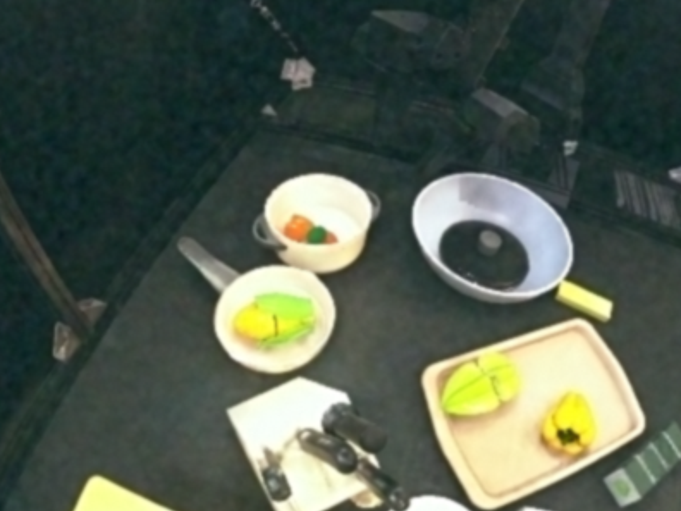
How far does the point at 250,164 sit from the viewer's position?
0.63m

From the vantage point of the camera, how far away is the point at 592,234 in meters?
0.57

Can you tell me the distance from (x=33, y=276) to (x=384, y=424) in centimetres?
33.7

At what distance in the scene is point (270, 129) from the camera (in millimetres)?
688

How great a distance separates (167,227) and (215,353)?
17.7 cm

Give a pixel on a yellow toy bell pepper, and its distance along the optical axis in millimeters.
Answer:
[576, 420], 346 millimeters

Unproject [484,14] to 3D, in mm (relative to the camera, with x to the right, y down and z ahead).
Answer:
(109, -184, 303)

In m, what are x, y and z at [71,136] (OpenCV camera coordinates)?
(-0.241, -0.110, 0.354)

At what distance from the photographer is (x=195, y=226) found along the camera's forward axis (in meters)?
0.55

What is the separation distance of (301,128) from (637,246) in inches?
20.72

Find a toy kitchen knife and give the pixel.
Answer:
(348, 456)

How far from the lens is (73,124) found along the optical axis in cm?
35.1

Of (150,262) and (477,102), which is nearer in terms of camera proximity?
(477,102)

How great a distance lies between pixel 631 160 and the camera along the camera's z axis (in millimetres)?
687

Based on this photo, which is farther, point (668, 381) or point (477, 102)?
point (668, 381)

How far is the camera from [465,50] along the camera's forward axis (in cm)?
31.0

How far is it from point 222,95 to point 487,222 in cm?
39.7

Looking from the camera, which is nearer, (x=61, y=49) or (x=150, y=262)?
(x=61, y=49)

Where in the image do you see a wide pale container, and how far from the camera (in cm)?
(547, 229), 52.4 cm

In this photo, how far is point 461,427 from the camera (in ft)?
1.27

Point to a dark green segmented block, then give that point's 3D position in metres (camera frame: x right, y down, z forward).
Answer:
(626,474), at (0.259, 0.191, 0.320)
